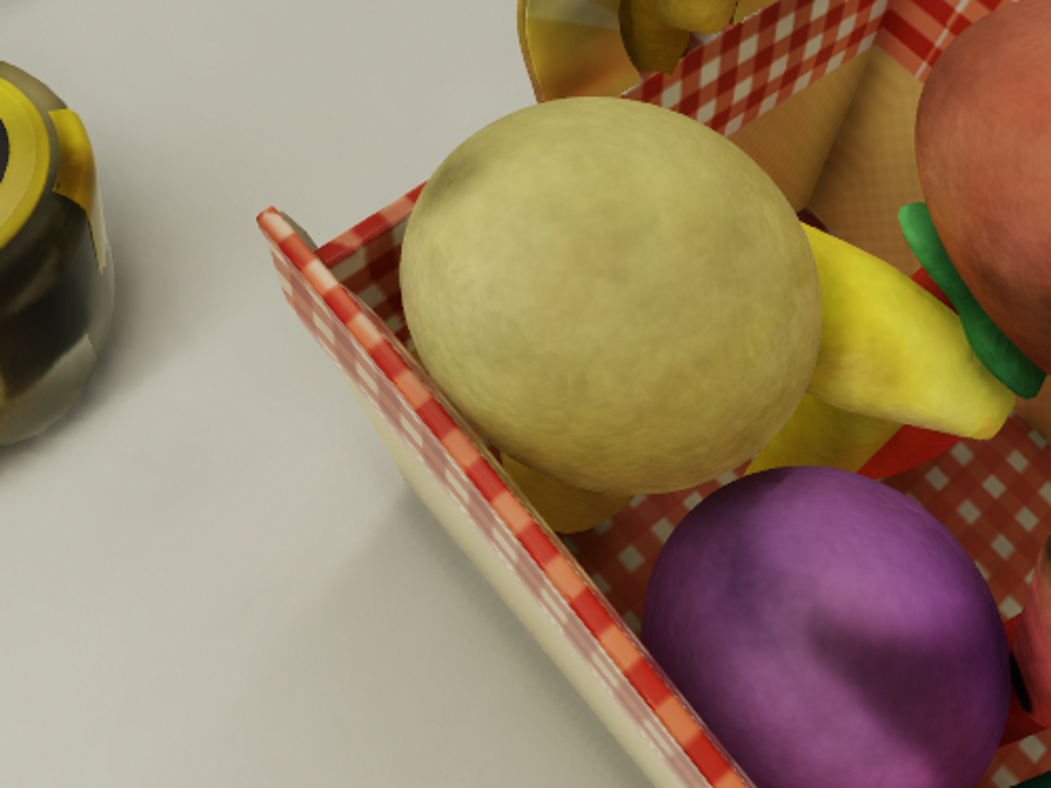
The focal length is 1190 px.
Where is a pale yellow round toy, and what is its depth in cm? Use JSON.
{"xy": [677, 364], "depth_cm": 16.1}
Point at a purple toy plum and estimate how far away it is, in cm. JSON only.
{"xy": [883, 742], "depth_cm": 16.6}
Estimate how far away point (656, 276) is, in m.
0.16
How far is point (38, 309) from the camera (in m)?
0.24
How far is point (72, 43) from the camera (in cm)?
32.8
